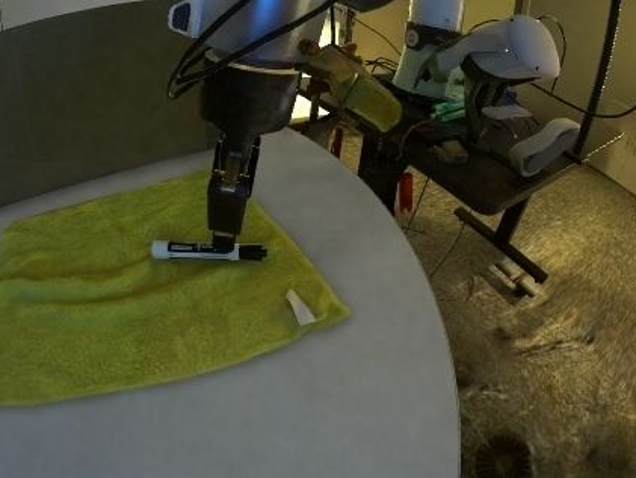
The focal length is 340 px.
Prompt: Estimate the distance from the camera to the black marker @ (192, 253). Use a full sentence.
Response: The black marker @ (192, 253) appears at a camera distance of 13 inches.

Prompt: I'd like the distance from the camera to the yellow cloth @ (56, 292). Use a full sentence.
Response: Along the camera's viewing axis, the yellow cloth @ (56, 292) is 10 inches out.

Prompt: Of the point at (213, 241) and the point at (67, 109), which lies nearer to the camera? Use a full sentence.
Response: Between the point at (213, 241) and the point at (67, 109), the one that comes first in depth is the point at (213, 241).

Prompt: For this image, determine the depth of the point at (325, 445). Use a full sentence.
Response: The image puts the point at (325, 445) at a depth of 8 inches.

